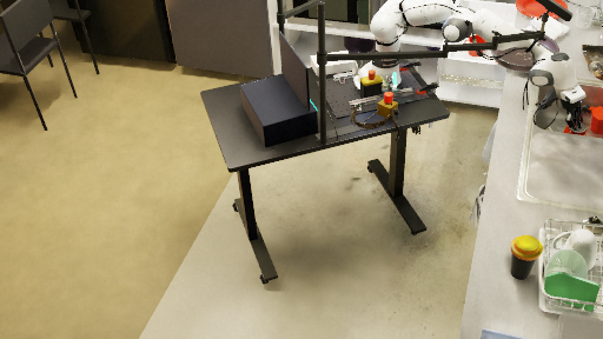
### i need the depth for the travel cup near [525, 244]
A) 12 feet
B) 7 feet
B

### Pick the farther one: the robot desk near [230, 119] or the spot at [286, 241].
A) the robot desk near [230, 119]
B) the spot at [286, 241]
B

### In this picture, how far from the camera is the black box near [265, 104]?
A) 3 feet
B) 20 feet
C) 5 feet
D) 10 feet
D

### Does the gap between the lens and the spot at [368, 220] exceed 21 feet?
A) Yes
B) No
B

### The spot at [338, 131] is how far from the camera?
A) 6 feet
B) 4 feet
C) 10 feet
C

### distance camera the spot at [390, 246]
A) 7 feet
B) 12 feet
B

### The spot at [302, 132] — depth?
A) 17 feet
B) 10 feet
B

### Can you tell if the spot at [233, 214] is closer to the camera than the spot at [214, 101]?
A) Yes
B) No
B

